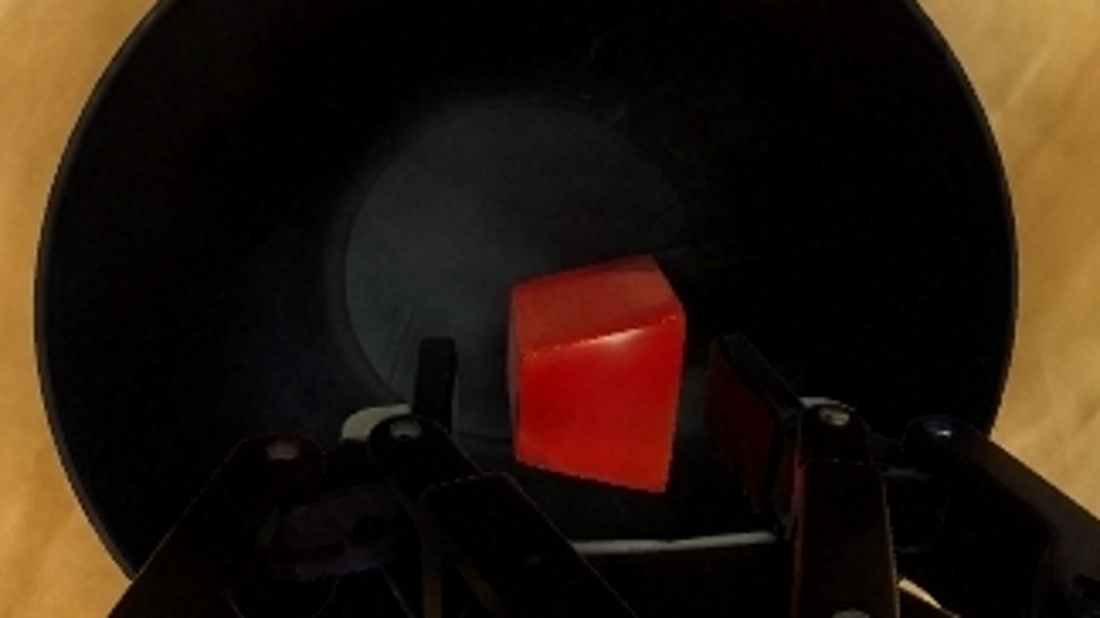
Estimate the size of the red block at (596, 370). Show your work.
Physical size ≈ 3.5 cm
Endpoints: (506, 366), (678, 374)
Size in the image = sqrt((678 - 506)^2 + (374 - 366)^2) = 172 px
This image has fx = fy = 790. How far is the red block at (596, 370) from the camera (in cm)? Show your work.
Distance from the camera = focal length * physical size / size in the image = 790 * 3.5 / 172 = 16.1 cm
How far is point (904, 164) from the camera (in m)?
0.135
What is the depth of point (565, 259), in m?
0.179
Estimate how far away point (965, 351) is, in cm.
13.5
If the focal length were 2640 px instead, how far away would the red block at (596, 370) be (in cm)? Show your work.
Distance from the camera = focal length * physical size / size in the image = 2640 * 3.5 / 172 = 53.7 cm
